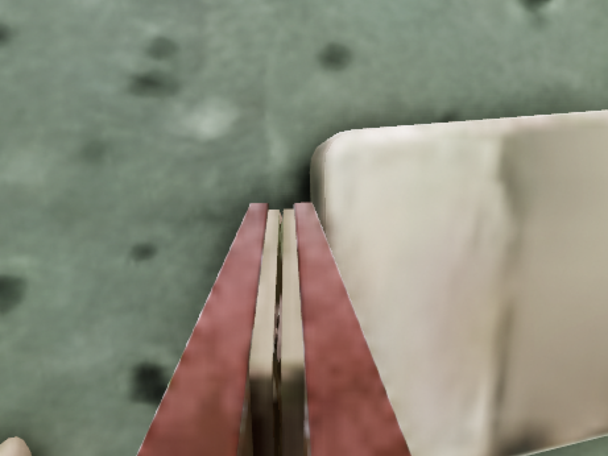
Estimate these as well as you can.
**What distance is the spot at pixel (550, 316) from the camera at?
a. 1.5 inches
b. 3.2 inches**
b. 3.2 inches

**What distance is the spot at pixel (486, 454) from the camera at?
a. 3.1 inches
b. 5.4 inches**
a. 3.1 inches

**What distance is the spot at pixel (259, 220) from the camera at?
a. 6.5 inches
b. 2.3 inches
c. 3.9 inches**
b. 2.3 inches

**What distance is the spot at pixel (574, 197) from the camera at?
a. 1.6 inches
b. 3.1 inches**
b. 3.1 inches

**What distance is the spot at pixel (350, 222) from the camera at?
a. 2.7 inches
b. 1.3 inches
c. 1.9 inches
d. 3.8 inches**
a. 2.7 inches

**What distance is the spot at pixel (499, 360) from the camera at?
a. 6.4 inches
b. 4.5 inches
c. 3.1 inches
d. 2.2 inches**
c. 3.1 inches

